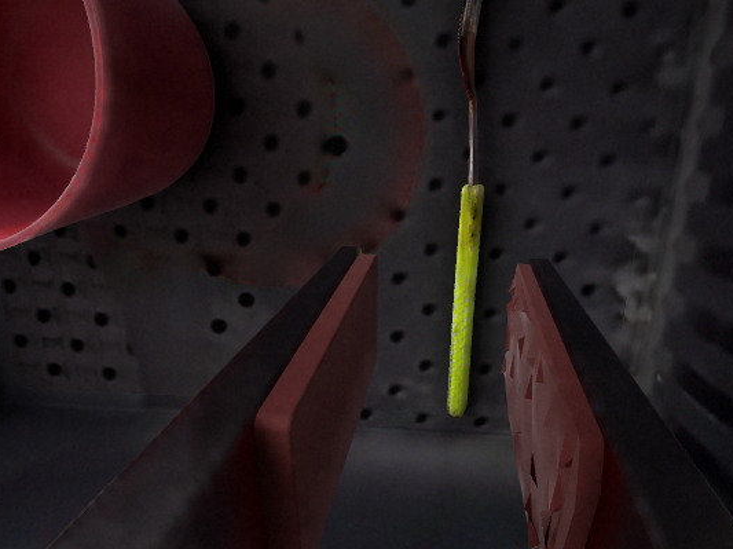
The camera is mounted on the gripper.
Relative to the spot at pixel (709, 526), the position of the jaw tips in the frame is higher.
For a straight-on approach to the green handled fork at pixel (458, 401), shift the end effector 0.5 centimeters to the right and 8.2 centimeters down.
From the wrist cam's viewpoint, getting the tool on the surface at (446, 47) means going up.
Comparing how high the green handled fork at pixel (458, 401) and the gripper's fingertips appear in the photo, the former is lower.
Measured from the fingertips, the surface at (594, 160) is 12.4 centimeters away.
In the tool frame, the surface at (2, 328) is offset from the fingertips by 20.0 centimeters to the left, 6.0 centimeters down and 9.5 centimeters forward.
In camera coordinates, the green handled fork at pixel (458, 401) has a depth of 18.6 centimeters.
